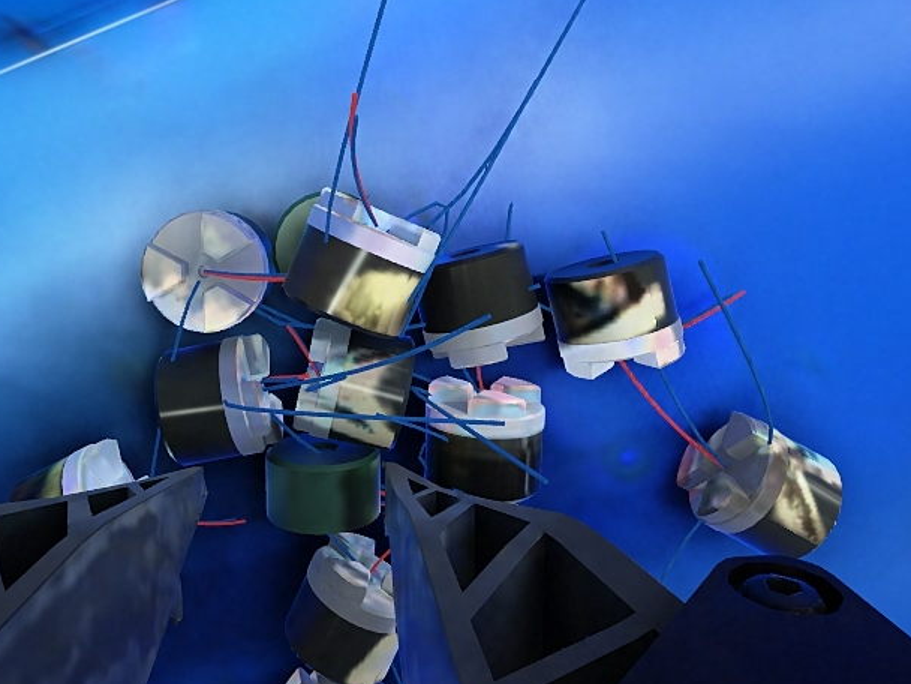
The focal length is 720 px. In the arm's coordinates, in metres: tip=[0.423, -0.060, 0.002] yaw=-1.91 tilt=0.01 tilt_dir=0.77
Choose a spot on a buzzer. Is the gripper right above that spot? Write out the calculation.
Buzzer: at (339, 626)
Going straight down, the gripper lands at: (302, 499)
Gap right in the picture ~ 0.005 m
Gap up in the picture ~ -0.020 m
Picture right, in the arm's axes = (cos(yaw), sin(yaw)) = (cos(-1.91), sin(-1.91)) = (-0.333, -0.943)
Picture up, in the arm's axes = (-sin(yaw), cos(yaw)) = (0.943, -0.333)
Move = gap right * picture right + gap up * picture up = 0.005 * (-0.333, -0.943) + (-0.020) * (0.943, -0.333) = (-0.021, 0.002) m
Goal = tip + move = (0.423, -0.060) + (-0.021, 0.002) = (0.402, -0.058) m
Length of the move = sqrt((-0.021)**2 + 0.002**2) = 0.021 m
Lined up (within 0.02 m)? 0.021 >= 0.02, so no
